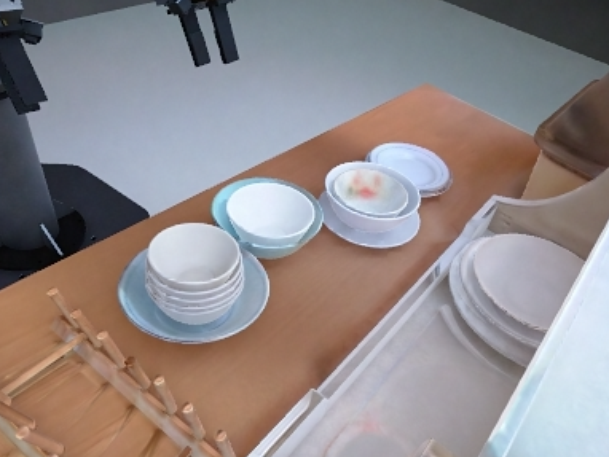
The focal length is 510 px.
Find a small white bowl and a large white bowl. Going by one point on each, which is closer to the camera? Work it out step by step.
Small white bowl: at (187, 246), depth: about 59.2 cm
Large white bowl: at (349, 218), depth: about 72.3 cm
Depths: 59.2 < 72.3
Closer: small white bowl
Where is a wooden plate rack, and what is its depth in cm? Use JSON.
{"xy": [133, 389], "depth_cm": 52.8}
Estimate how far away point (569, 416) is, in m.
0.29
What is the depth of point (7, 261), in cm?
116.2
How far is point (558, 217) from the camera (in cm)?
73.3
